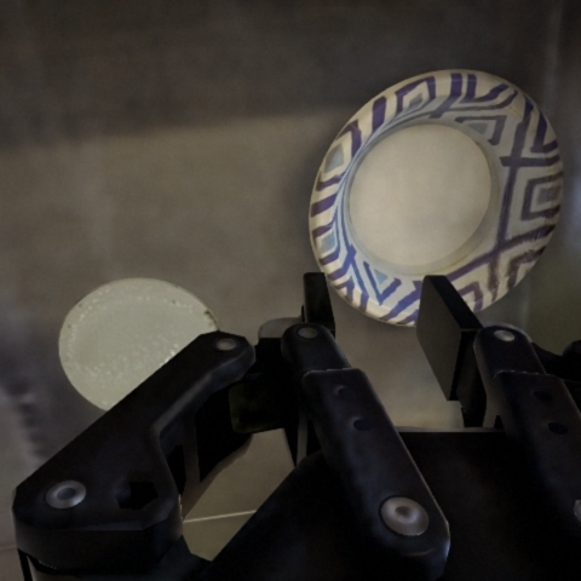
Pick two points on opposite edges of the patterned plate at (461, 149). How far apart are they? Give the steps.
Real size ≈ 15.1 cm
Edges: (339, 295), (533, 101)
Apparent size = √((533 − 339)² + (295 − 101)²) = 274 px
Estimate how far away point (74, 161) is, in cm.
31.8
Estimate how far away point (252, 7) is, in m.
0.293
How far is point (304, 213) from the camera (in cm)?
34.5
